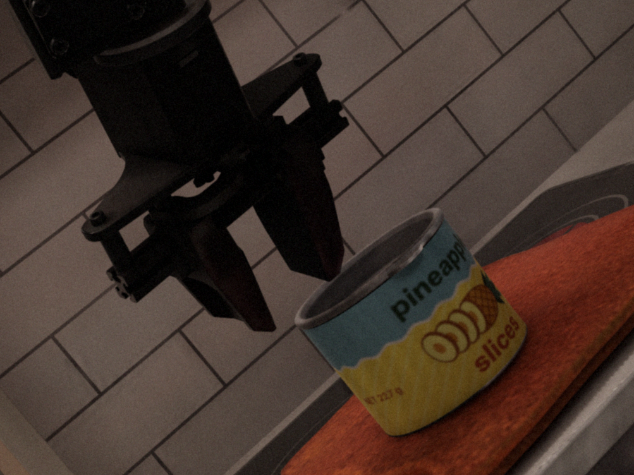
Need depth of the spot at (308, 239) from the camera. It's about 42.7 centimeters away.
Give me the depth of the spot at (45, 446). 53.6 centimeters.
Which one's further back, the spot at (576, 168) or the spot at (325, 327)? The spot at (576, 168) is further.
